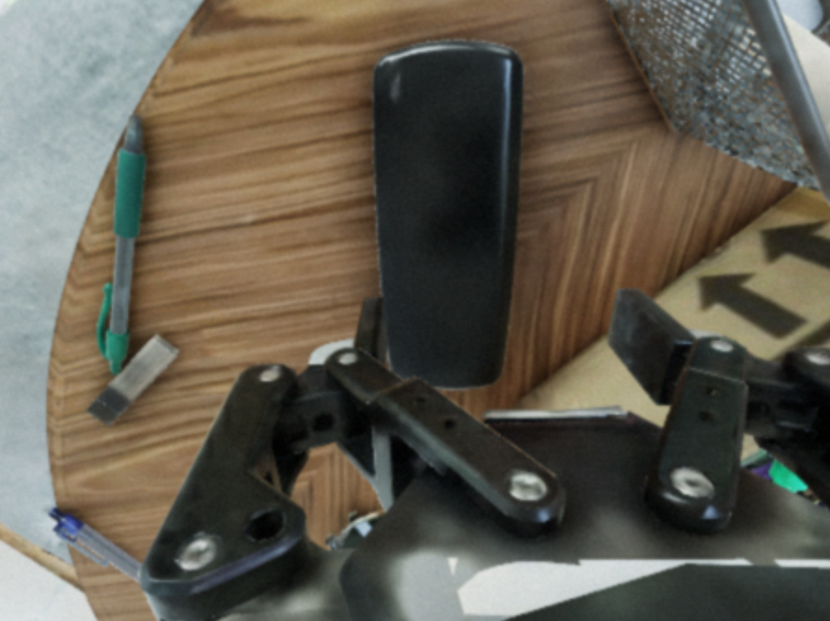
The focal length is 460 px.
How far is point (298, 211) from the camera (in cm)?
22.8
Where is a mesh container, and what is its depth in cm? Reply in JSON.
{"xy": [655, 23], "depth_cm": 15.4}
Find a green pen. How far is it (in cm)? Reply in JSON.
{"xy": [121, 224], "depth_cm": 22.0}
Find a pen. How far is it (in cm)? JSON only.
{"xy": [88, 538], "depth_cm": 32.1}
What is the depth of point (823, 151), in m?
0.114
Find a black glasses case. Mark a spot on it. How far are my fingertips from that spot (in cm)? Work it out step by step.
Where the fingertips would meet: pixel (493, 307), depth ≈ 16.9 cm
Black glasses case: pixel (428, 138), depth ≈ 18.7 cm
Forward = object depth - fingertip depth = 18.7 - 16.9 = 1.8 cm
Right of the fingertips ≈ -2.3 cm
Down from the fingertips ≈ -7.0 cm
Total distance = √(forward² + right² + down²) = √(1.8² + (-2.3)² + (-7.0)²) = 7.6 cm
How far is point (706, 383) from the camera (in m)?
0.093
